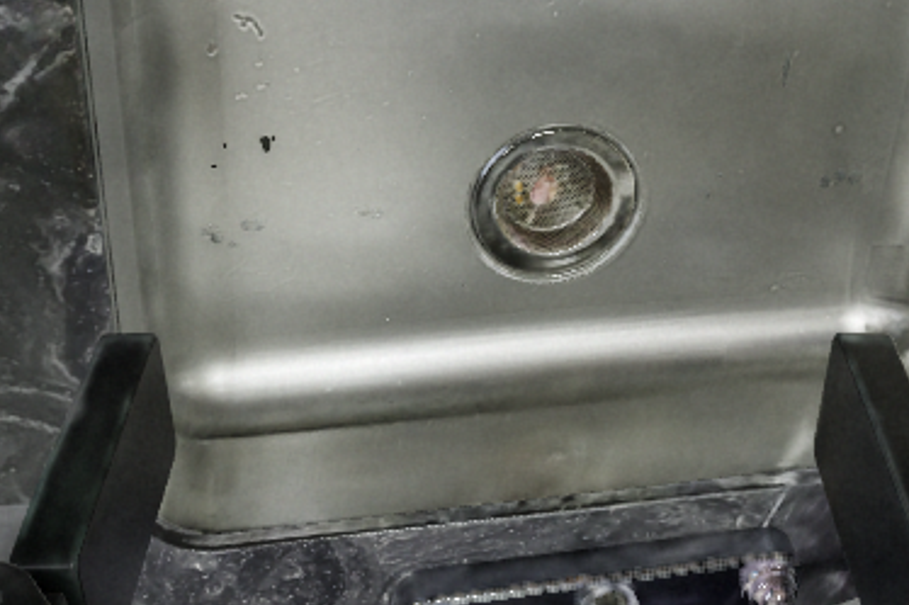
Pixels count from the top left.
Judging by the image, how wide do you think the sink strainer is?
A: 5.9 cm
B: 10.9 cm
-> B: 10.9 cm
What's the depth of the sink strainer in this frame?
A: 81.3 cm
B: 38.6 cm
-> A: 81.3 cm
